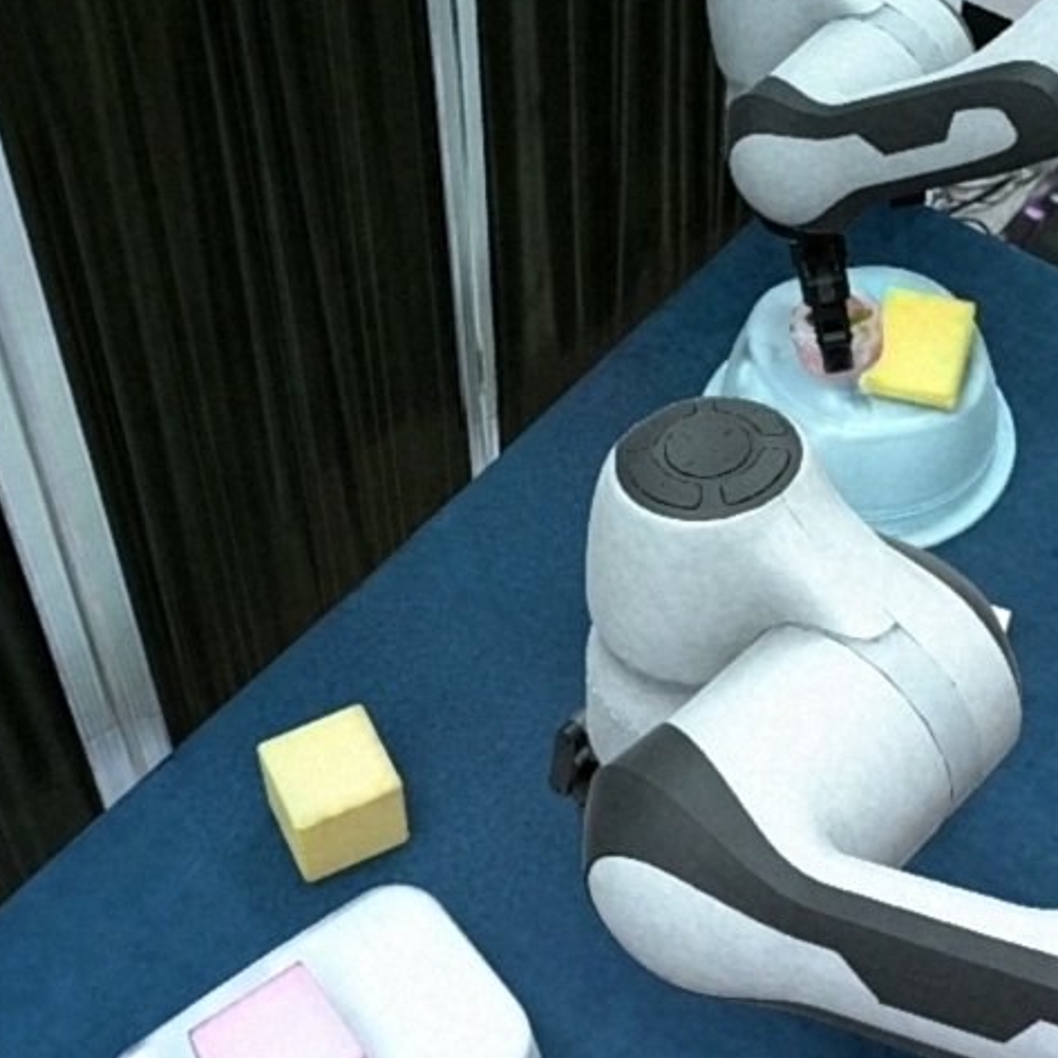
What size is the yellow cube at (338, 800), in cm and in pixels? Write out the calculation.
Real span ≈ 9.6 cm
Opposite edges: (306, 725), (363, 858)
Span in the image = sqrt((363 - 306)^2 + (858 - 725)^2) = 145 px
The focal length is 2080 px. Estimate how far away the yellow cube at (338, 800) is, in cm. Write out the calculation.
Distance from the camera = focal length * real span / span in the image = 2080 * 9.6 / 145 = 137.7 cm
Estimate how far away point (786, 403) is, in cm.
151.7
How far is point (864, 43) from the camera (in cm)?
124.7
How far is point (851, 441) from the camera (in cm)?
150.4
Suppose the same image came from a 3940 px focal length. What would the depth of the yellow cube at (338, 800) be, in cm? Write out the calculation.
Distance from the camera = focal length * real span / span in the image = 3940 * 9.6 / 145 = 260.9 cm
